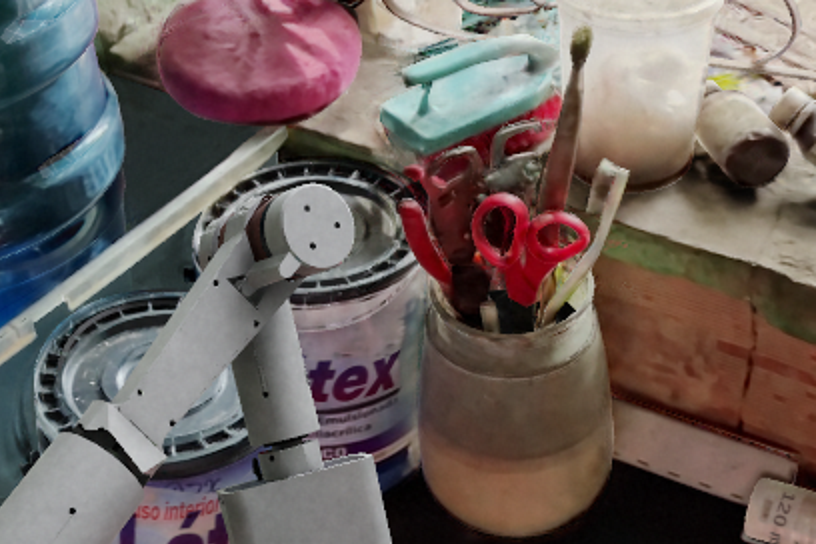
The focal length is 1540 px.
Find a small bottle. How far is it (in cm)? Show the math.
Location: (745, 141)
Edges: (713, 157), (764, 114)
Size in the image = √((764 - 713)² + (157 - 114)²) = 67 px
True size ≈ 4.5 cm
Distance from the camera = focal length · true size / size in the image = 1540 · 4.5 / 67 = 103.4 cm
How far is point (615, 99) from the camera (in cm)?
104.1
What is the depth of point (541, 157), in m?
1.13
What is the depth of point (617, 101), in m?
1.04
